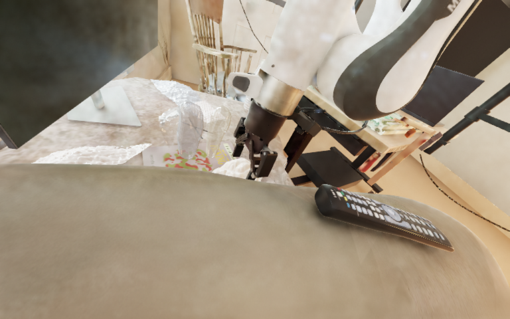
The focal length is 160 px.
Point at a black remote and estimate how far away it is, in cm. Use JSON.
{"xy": [370, 209], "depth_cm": 20.1}
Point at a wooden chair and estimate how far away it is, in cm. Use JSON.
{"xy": [211, 6], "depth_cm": 104.5}
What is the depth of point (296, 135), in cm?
74.9
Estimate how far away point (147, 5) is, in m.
0.46
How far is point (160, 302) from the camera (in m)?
0.11
